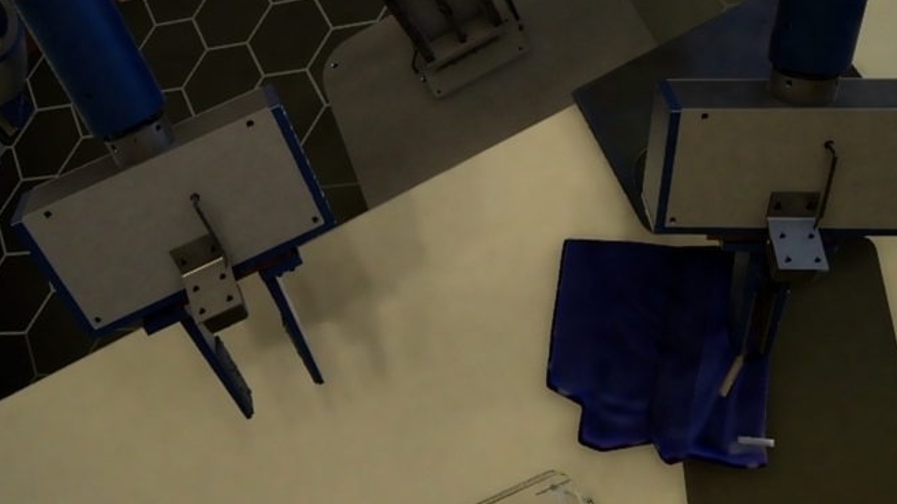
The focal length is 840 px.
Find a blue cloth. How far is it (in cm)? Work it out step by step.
Location: (642, 364)
Endpoints: (658, 451), (667, 244)
Size in pixels = √((667 - 658)² + (451 - 244)²) = 207 px
Actual size ≈ 15.2 cm
Distance = focal length × actual size / size in pixels = 840 × 15.2 / 207 = 61.7 cm
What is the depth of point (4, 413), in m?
0.829
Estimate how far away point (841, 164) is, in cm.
47.5
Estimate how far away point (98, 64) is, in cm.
42.2
